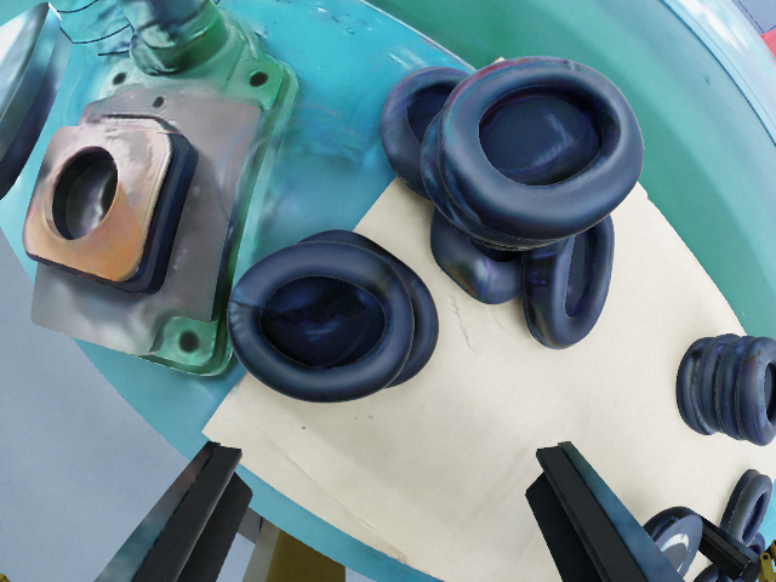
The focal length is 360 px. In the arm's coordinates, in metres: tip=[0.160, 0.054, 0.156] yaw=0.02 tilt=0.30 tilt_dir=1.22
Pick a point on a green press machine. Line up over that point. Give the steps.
Green press machine: at (197, 182)
Going straight down, the gripper lands at: (370, 393)
Error right in the picture: about -0.097 m
Error up in the picture: about 0.115 m
Picture right, in the arm's axes = (cos(yaw), sin(yaw)) = (cos(0.02), sin(0.02)) = (1.000, 0.020)
Picture up, in the arm's axes = (-sin(yaw), cos(yaw)) = (-0.020, 1.000)
Move = error right * picture right + error up * picture up = -0.097 * (1.000, 0.020) + 0.115 * (-0.020, 1.000) = (-0.099, 0.113) m
Goal = tip + move = (0.160, 0.054) + (-0.099, 0.113) = (0.061, 0.167) m
Length of the move = sqrt((-0.099)^2 + 0.113^2) = 0.150 m
Already lined up (within 0.02 m)? 0.150 >= 0.02, so no
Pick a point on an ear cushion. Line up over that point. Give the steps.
Ear cushion: at (683, 384)
Going straight down, the gripper lands at: (370, 393)
Error right in the picture: about 0.252 m
Error up in the picture: about -0.015 m (as if seen from straight overhead; perspective puts the point's pixel above the landing spot)
Picture right, in the arm's axes = (cos(yaw), sin(yaw)) = (cos(0.02), sin(0.02)) = (1.000, 0.020)
Picture up, in the arm's axes = (-sin(yaw), cos(yaw)) = (-0.020, 1.000)
Move = error right * picture right + error up * picture up = 0.252 * (1.000, 0.020) + (-0.015) * (-0.020, 1.000) = (0.252, -0.010) m
Goal = tip + move = (0.160, 0.054) + (0.252, -0.010) = (0.412, 0.044) m
Length of the move = sqrt(0.252^2 + (-0.010)^2) = 0.252 m
Already lined up (within 0.02 m)? 0.252 >= 0.02, so no
